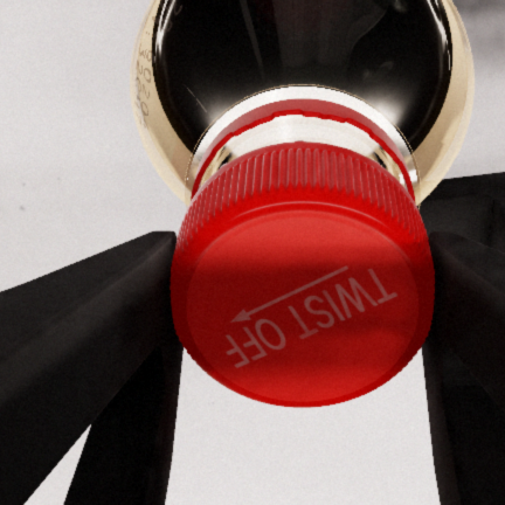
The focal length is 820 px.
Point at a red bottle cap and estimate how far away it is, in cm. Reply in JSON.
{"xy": [299, 285], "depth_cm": 8.6}
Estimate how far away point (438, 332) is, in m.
0.086
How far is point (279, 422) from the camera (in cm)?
32.2
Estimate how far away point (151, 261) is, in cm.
7.6
